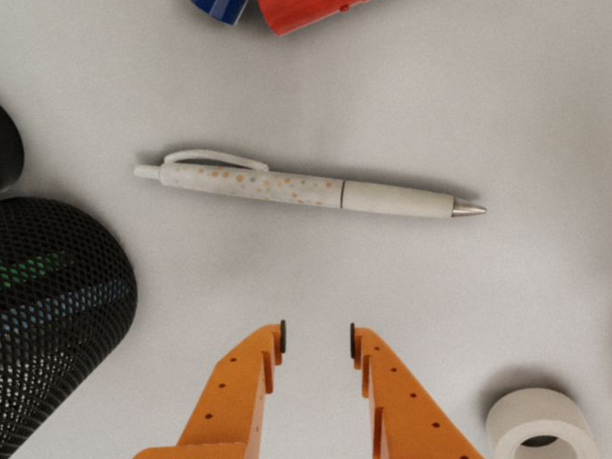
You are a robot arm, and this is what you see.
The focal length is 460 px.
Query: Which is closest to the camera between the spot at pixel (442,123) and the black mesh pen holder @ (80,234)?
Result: Between the spot at pixel (442,123) and the black mesh pen holder @ (80,234), the one more in the foreground is the spot at pixel (442,123).
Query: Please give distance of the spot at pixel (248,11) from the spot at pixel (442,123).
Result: The spot at pixel (442,123) lies at a distance from the spot at pixel (248,11) of about 82 millimeters.
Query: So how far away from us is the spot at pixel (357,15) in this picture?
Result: The estimated depth of the spot at pixel (357,15) from the camera is 161 millimeters.
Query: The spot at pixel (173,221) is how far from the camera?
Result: From where the picture was taken, the spot at pixel (173,221) is about 208 millimeters away.
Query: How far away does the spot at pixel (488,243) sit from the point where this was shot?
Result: The scene depth at the spot at pixel (488,243) is 181 millimeters.
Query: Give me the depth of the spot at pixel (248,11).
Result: The estimated depth of the spot at pixel (248,11) from the camera is 169 millimeters.
